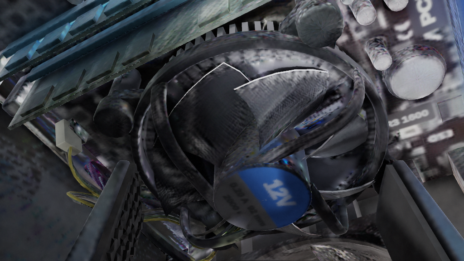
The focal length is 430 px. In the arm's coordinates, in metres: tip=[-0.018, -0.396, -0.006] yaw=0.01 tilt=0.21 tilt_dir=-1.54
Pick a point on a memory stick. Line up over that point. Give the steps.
Memory stick: pixel (30, 52)
Spot straight below the gripper: (257, 157)
Error right in the image ≈ -0.078 m
Error up in the image ≈ 0.039 m
Image right, in the arm's axes = (cos(yaw), sin(yaw)) = (cos(0.01), sin(0.01)) = (1.000, 0.010)
Image up, in the arm's axes = (-sin(yaw), cos(yaw)) = (-0.010, 1.000)
Move = error right * image right + error up * image up = -0.078 * (1.000, 0.010) + 0.039 * (-0.010, 1.000) = (-0.078, 0.038) m
Target = tip + move = (-0.018, -0.396) + (-0.078, 0.038) = (-0.096, -0.358) m
Length of the move = sqrt((-0.078)^2 + 0.038^2) = 0.087 m
Lined up before the move (within 0.02 m)? 0.087 >= 0.02, so no
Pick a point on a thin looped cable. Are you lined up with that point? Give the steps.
Thin looped cable: pixel (69, 137)
Spot straight below the gripper: (257, 157)
Error right in the image ≈ -0.076 m
Error up in the image ≈ -0.003 m
Image right, in the arm's axes = (cos(yaw), sin(yaw)) = (cos(0.01), sin(0.01)) = (1.000, 0.010)
Image up, in the arm's axes = (-sin(yaw), cos(yaw)) = (-0.010, 1.000)
Move = error right * image right + error up * image up = -0.076 * (1.000, 0.010) + (-0.003) * (-0.010, 1.000) = (-0.076, -0.004) m
Target = tip + move = (-0.018, -0.396) + (-0.076, -0.004) = (-0.094, -0.400) m
Length of the move = sqrt((-0.076)^2 + (-0.004)^2) = 0.076 m
Lined up (within 0.02 m)? 0.076 >= 0.02, so no
